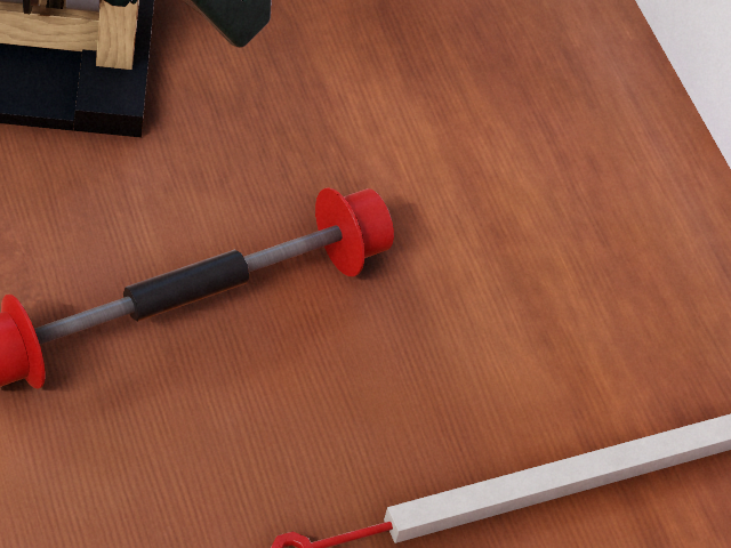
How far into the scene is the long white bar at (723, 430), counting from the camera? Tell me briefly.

About 75.1 centimeters from the camera.

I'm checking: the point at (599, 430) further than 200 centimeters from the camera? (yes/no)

No.

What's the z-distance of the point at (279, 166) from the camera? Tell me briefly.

The camera is 81.1 centimeters from the point at (279, 166).

